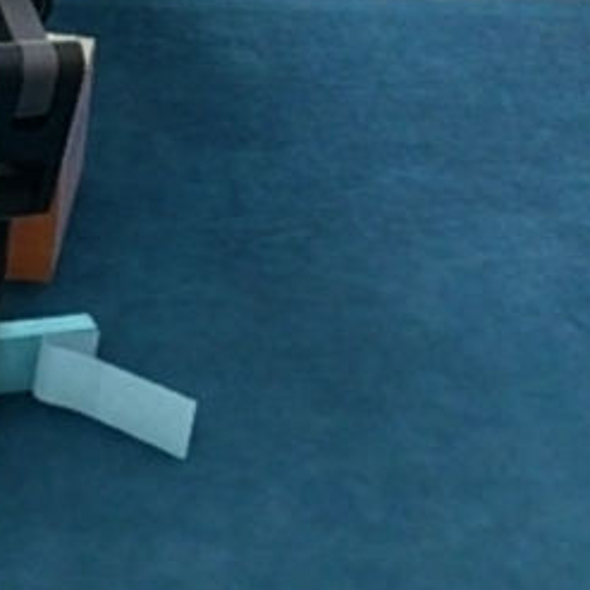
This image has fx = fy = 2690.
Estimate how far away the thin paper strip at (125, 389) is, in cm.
83.3
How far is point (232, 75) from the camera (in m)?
1.041
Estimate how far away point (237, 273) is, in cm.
89.4
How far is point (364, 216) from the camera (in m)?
0.945
